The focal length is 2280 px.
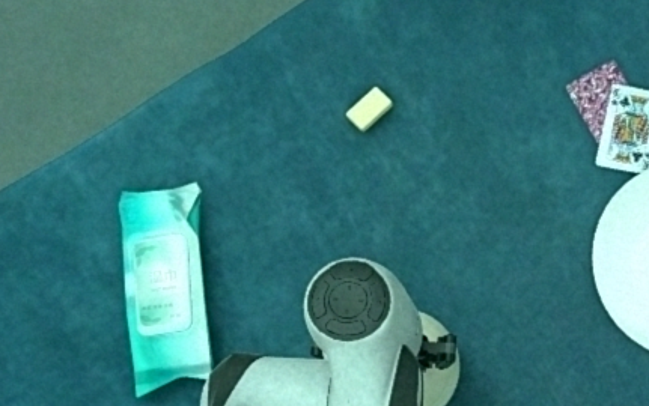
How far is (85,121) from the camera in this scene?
3.150 meters

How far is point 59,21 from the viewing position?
10.448 ft

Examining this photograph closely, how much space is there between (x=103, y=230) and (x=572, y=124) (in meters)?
0.496

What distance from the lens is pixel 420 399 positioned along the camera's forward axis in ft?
6.324

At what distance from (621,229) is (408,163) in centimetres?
22.9

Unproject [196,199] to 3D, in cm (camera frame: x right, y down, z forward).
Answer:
(-13.0, -0.4, 232.1)

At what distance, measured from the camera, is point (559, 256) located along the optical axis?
2287mm

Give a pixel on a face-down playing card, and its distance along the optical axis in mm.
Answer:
[594,109], 2310 mm

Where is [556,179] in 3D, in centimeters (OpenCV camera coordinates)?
(23.5, -2.4, 230.4)

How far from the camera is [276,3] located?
123.79 inches

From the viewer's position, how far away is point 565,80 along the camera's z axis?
2323 millimetres

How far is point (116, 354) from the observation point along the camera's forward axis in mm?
2333

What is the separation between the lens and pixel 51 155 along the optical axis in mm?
3147
